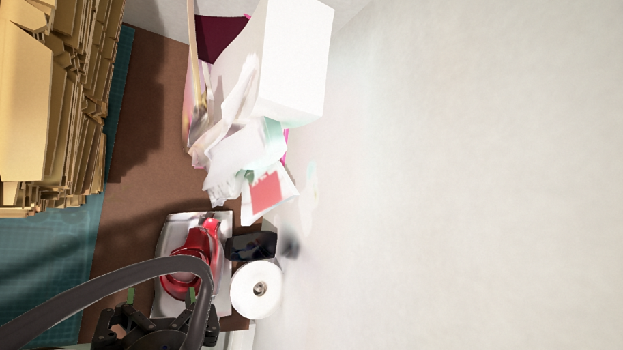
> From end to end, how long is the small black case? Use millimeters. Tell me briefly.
107 mm or so.
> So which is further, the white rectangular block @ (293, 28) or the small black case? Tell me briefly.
It's the small black case.
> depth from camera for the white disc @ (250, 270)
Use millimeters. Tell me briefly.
The white disc @ (250, 270) sits about 608 mm away.
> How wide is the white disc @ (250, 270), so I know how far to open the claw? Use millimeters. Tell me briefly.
Close to 104 mm.
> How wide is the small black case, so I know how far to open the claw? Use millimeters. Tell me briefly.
57 mm or so.
